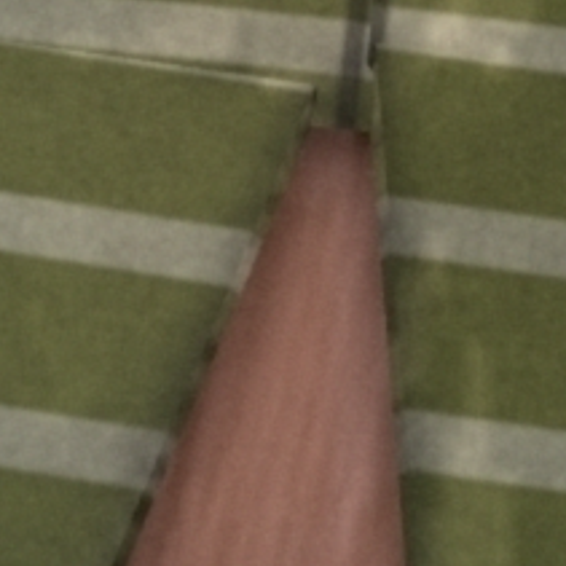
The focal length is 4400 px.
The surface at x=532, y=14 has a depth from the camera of 51.7 cm.
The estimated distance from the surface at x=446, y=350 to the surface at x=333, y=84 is 3.6 cm.
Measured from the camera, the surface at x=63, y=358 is 49.7 cm away.
